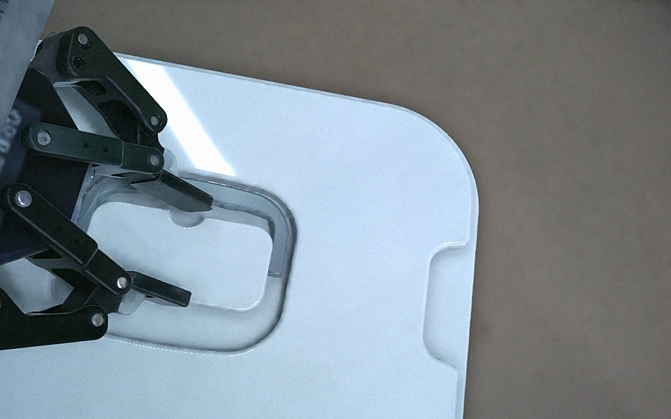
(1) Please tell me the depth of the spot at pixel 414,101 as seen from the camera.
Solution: Roughly 0.384 meters.
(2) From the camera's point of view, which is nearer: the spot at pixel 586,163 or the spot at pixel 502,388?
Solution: The spot at pixel 502,388.
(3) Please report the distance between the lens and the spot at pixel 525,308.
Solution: Roughly 0.346 meters.
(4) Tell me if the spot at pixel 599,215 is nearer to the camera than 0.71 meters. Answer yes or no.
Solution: Yes.
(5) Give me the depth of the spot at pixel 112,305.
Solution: Roughly 0.260 meters.
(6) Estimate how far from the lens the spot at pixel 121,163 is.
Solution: Roughly 0.258 meters.
